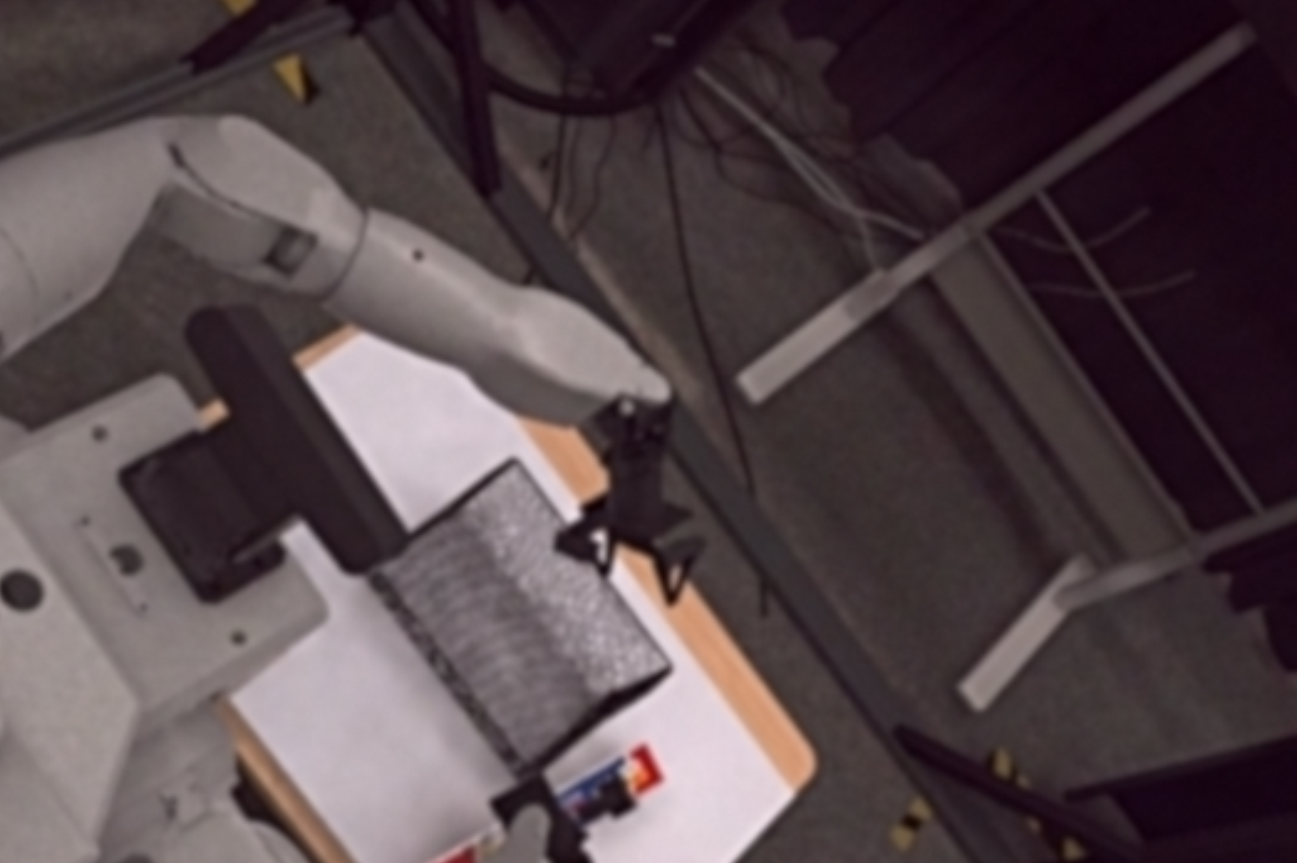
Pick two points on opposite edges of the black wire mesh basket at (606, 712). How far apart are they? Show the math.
Physical size ≈ 31.4 cm
Edge pixels: (436, 513), (597, 727)
Size in the image = √((597 - 436)² + (727 - 513)²) = 268 px
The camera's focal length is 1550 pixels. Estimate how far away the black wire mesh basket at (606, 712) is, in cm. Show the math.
Depth = focal length × physical size / size in the image = 1550 × 31.4 / 268 = 181.6 cm
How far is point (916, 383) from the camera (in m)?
3.26
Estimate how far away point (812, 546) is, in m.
2.97
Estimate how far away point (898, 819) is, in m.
2.88
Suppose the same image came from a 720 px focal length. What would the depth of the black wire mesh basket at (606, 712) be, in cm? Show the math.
Depth = focal length × physical size / size in the image = 720 × 31.4 / 268 = 84.4 cm
